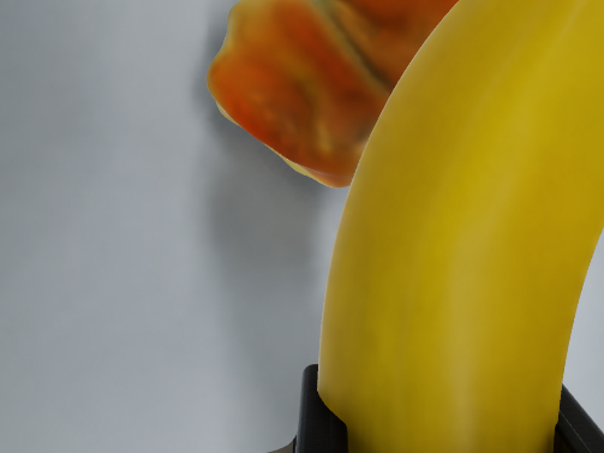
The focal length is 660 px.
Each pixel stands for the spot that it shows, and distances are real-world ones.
| the point at (598, 443) to the point at (386, 111) straight line | 5 cm |
| the point at (598, 443) distance from lens | 8 cm |
| distance the point at (515, 392) to the point at (557, 107) | 4 cm |
